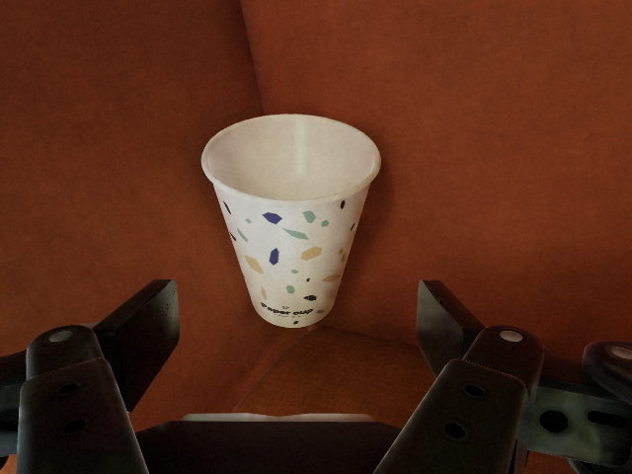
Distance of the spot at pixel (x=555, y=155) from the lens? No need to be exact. Roughly 17 cm.
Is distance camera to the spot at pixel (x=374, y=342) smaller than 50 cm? Yes.
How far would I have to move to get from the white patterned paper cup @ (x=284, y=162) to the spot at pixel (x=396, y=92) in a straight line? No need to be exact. Roughly 8 cm.
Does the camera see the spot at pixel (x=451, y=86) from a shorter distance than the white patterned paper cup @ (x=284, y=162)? Yes.
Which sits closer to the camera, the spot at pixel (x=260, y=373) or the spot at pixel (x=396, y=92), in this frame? The spot at pixel (x=396, y=92).
